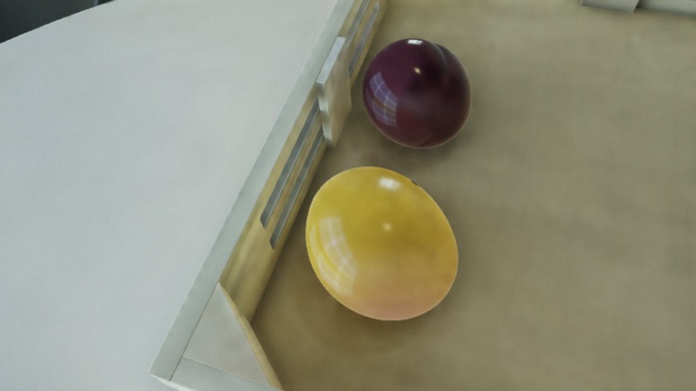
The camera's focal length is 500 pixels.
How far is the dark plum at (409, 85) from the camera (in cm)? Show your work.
Real span ≈ 5.3 cm
Opposite edges: (377, 53), (457, 132)
Span in the image = sqrt((457 - 377)^2 + (132 - 53)^2) = 112 px
Distance = focal length * real span / span in the image = 500 * 5.3 / 112 = 23.7 cm
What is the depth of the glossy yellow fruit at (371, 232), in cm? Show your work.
Real span ≈ 6.1 cm
Opposite edges: (334, 176), (425, 312)
Span in the image = sqrt((425 - 334)^2 + (312 - 176)^2) = 164 px
Distance = focal length * real span / span in the image = 500 * 6.1 / 164 = 18.6 cm
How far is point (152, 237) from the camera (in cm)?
25.1
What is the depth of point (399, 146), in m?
0.27
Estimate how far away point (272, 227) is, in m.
0.22
